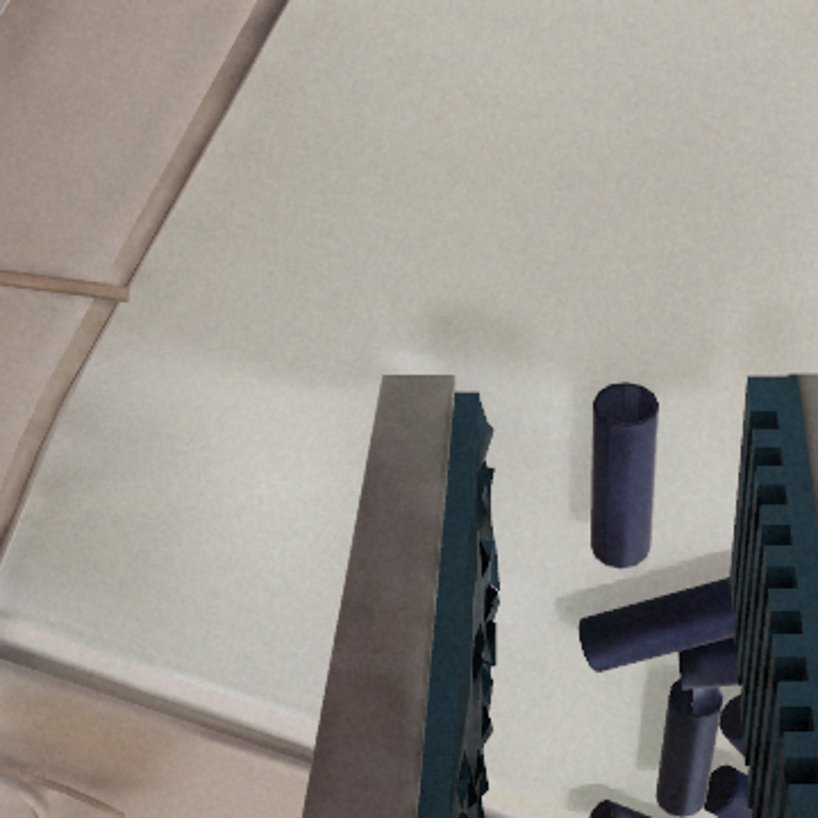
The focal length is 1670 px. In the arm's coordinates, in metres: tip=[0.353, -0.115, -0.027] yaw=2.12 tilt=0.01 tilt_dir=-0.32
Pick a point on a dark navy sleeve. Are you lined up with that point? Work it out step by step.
Dark navy sleeve: at (619, 448)
Spot straight below the gripper: (618, 324)
Offset right in the image ≈ 0.000 m
Offset up in the image ≈ -0.011 m
Image right, in the arm's axes = (cos(yaw), sin(yaw)) = (cos(2.12), sin(2.12)) = (-0.522, 0.853)
Image up, in the arm's axes = (-sin(yaw), cos(yaw)) = (-0.853, -0.522)
Move = offset right * image right + offset up * image up = 0.000 * (-0.522, 0.853) + (-0.011) * (-0.853, -0.522) = (0.009, 0.006) m
Goal = tip + move = (0.353, -0.115) + (0.009, 0.006) = (0.362, -0.109) m
Length of the move = sqrt(0.009^2 + 0.006^2) = 0.011 m
Lined up (within 0.02 m)? 0.011 < 0.02, so yes
